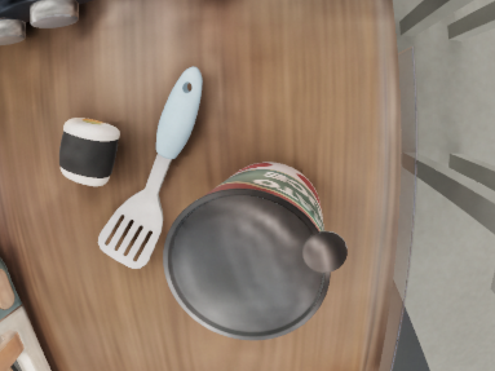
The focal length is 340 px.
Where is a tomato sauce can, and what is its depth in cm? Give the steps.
Location: (228, 255)
Endpoints: (182, 308), (321, 213)
Size in the image = √((321 − 182)² + (308 − 213)²) = 168 px
True size ≈ 6.8 cm
Distance = focal length × true size ÷ size in the image = 340 × 6.8 ÷ 168 = 13.8 cm
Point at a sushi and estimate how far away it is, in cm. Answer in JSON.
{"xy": [93, 144], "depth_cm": 17.0}
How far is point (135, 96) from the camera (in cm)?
19.0
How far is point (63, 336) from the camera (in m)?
0.257
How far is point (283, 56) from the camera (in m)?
0.170
